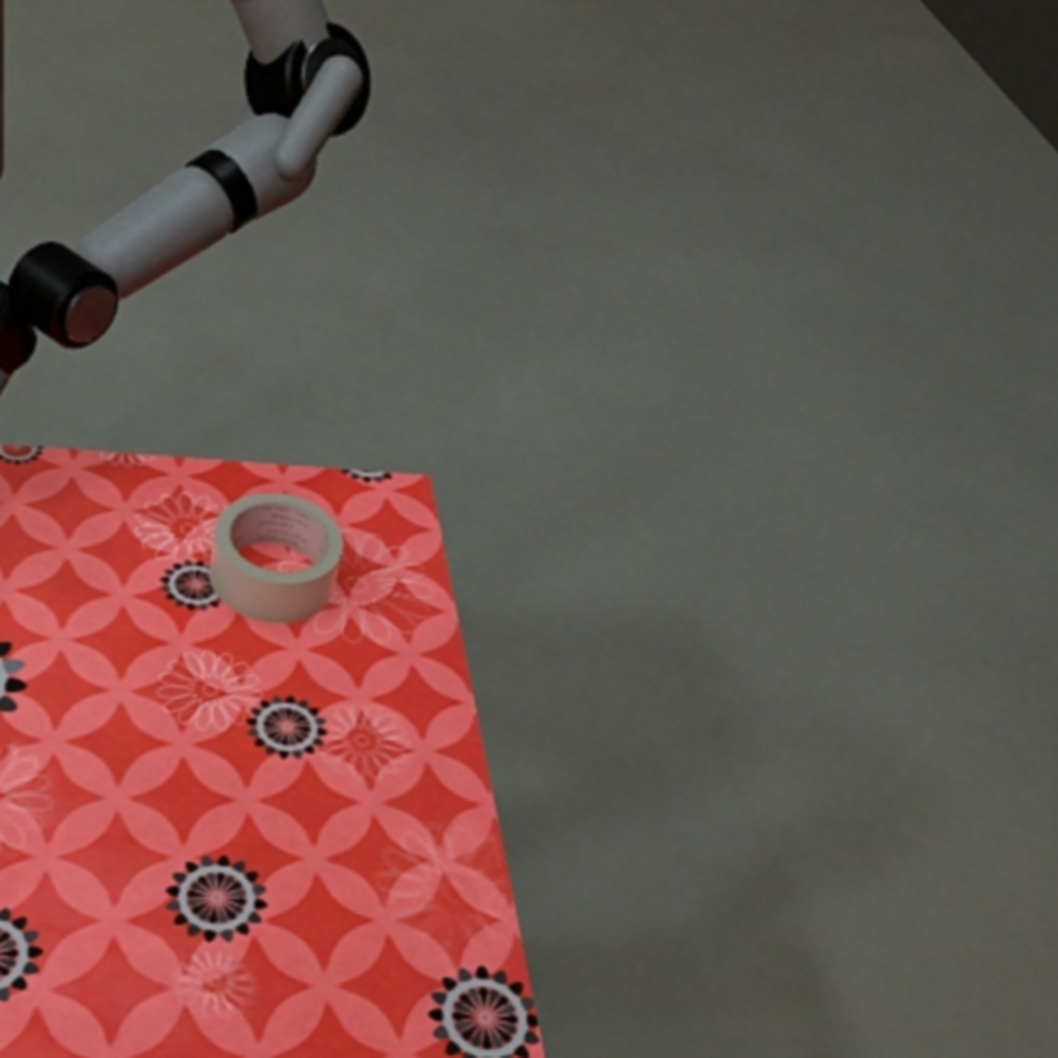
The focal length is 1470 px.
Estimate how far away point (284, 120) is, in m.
1.181
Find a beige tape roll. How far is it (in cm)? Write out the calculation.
Position in the image: (299, 591)
Opposite edges: (213, 545), (337, 570)
Apparent span = √((337 − 213)² + (570 − 545)²) = 126 px
Actual span ≈ 9.7 cm
Distance from the camera = focal length × actual span / apparent span = 1470 × 9.7 / 126 = 113.2 cm
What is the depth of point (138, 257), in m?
1.109
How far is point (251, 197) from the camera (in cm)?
116.1
